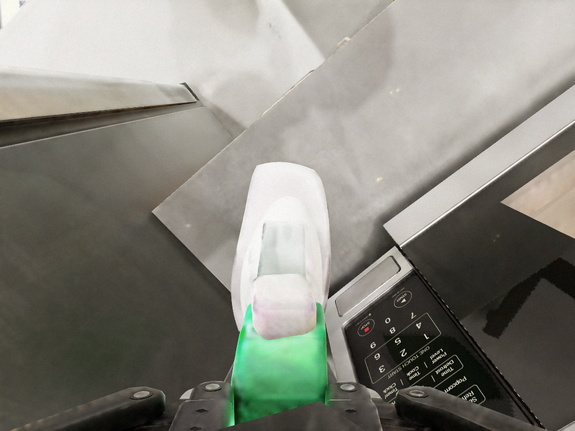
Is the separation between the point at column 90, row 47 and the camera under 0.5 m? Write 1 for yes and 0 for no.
0
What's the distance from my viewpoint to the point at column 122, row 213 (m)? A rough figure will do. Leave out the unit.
0.36
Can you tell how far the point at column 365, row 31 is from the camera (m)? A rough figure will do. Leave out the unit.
0.36
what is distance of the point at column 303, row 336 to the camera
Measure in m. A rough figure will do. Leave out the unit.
0.12
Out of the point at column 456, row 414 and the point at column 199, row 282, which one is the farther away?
point at column 199, row 282
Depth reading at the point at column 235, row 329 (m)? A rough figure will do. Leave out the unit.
0.41
